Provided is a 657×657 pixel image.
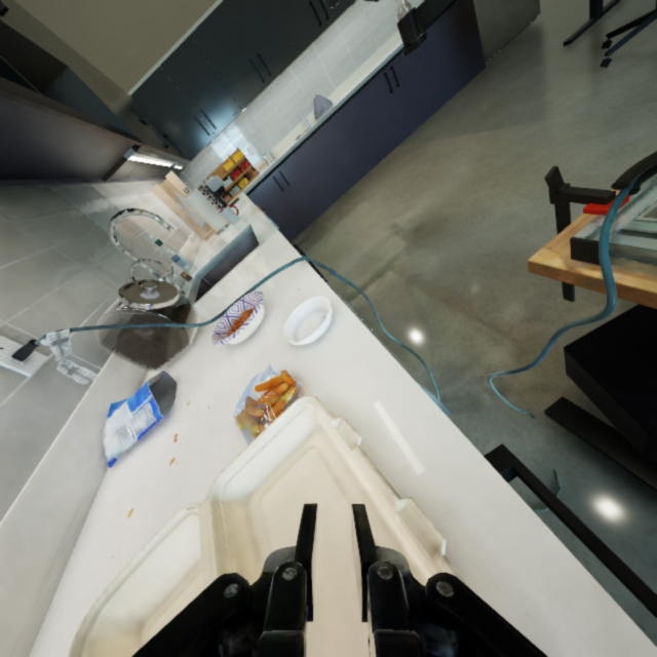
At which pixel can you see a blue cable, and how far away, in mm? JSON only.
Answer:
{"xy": [58, 347], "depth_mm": 540}

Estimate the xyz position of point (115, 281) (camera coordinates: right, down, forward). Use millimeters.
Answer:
(-822, -180, 1002)

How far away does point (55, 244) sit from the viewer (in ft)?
2.89

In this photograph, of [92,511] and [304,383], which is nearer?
[304,383]

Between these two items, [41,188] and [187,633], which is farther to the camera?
[41,188]

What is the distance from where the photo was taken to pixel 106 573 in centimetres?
33.9

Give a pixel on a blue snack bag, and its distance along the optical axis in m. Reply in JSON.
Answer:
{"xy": [157, 395], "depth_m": 0.604}

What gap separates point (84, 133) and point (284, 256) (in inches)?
41.33

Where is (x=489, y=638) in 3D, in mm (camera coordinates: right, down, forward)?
(44, 84, 71)

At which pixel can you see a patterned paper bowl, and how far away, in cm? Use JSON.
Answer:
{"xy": [250, 317], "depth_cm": 49.6}

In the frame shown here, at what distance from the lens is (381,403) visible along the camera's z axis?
0.839 feet

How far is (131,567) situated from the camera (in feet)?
0.84

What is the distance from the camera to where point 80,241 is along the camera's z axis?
1.00m

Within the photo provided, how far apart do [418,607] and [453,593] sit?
0.48 inches

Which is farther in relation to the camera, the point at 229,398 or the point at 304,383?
the point at 229,398

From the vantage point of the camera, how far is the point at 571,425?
0.75m

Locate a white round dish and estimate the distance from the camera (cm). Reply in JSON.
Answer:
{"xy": [312, 326], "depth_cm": 40.9}

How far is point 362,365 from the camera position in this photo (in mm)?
301

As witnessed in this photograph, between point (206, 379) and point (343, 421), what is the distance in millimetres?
390

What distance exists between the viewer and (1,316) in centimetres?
58.7

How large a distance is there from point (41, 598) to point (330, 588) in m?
0.49
